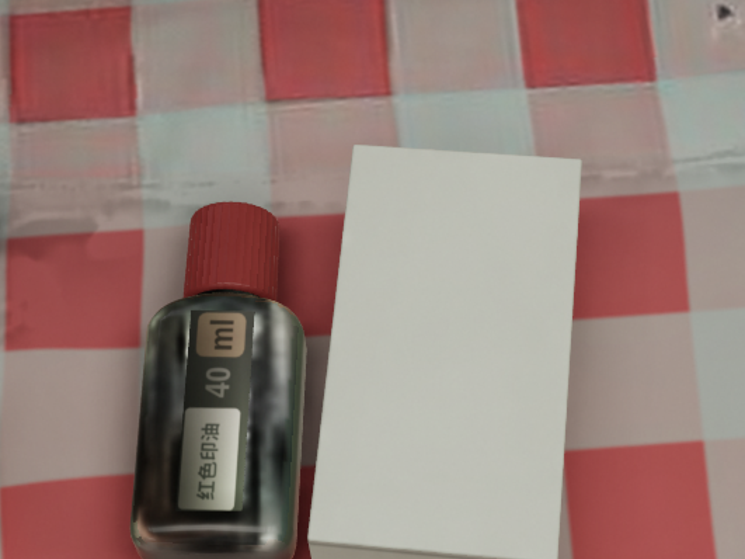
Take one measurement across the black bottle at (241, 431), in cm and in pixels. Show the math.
True size ≈ 4.5 cm
Edge pixels: (139, 426), (301, 434)
Size in pixels = √((301 − 139)² + (434 − 426)²) = 162 px
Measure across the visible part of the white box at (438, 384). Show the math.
True size ≈ 6.3 cm
Edge pixels: (325, 377), (568, 393)
Size in pixels = √((568 − 325)² + (393 − 377)²) = 244 px
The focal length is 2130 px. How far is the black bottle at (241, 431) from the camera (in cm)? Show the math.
Distance from the camera = focal length × true size ÷ size in pixels = 2130 × 4.5 ÷ 162 = 59.2 cm
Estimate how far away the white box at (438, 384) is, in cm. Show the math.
Distance from the camera = focal length × true size ÷ size in pixels = 2130 × 6.3 ÷ 244 = 55.0 cm
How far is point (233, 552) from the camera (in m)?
0.577
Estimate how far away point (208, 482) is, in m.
0.579
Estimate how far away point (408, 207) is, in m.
0.577
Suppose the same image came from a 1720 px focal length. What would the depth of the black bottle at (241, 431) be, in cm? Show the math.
Distance from the camera = focal length × true size ÷ size in pixels = 1720 × 4.5 ÷ 162 = 47.8 cm
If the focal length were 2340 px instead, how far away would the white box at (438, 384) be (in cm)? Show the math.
Distance from the camera = focal length × true size ÷ size in pixels = 2340 × 6.3 ÷ 244 = 60.4 cm
